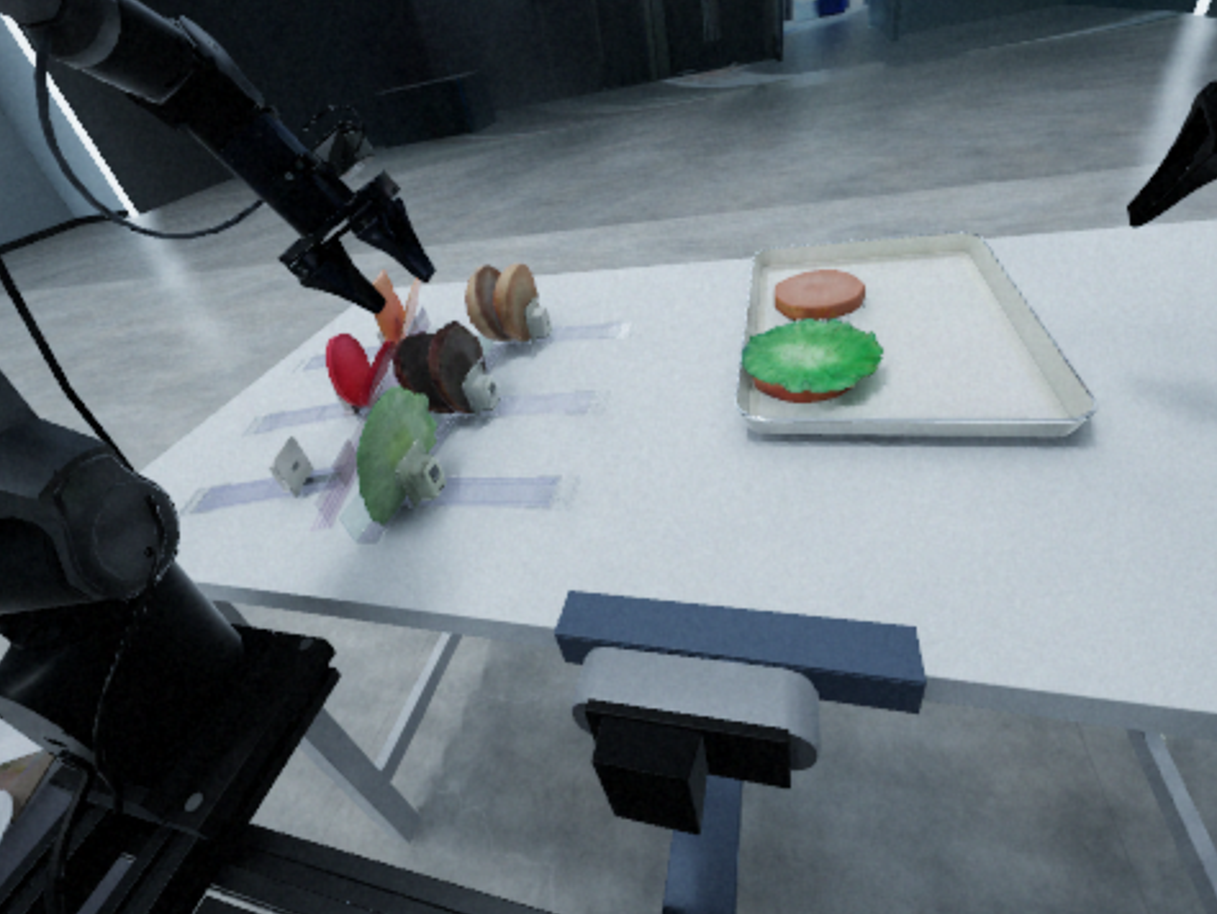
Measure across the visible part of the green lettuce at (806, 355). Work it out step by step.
Actual span ≈ 11.8 cm
Opposite edges: (742, 355), (880, 355)
Span in the image = 880 - 742 = 138 px
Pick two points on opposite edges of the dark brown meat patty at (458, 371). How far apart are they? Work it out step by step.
Actual span ≈ 9.1 cm
Opposite edges: (458, 321), (458, 413)
Span in the image = 413 - 321 = 92 px
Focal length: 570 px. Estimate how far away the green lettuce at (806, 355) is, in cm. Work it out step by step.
Distance from the camera = focal length · actual span / span in the image = 570 · 11.8 / 138 = 48.7 cm
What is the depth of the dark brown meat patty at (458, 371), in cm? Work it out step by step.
Distance from the camera = focal length · actual span / span in the image = 570 · 9.1 / 92 = 56.4 cm
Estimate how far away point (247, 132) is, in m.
0.44
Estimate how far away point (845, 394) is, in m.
0.51
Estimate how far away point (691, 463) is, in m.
0.47
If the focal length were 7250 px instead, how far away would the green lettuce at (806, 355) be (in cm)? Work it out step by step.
Distance from the camera = focal length · actual span / span in the image = 7250 · 11.8 / 138 = 619.9 cm
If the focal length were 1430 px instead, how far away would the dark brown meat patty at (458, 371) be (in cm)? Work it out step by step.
Distance from the camera = focal length · actual span / span in the image = 1430 · 9.1 / 92 = 141.4 cm
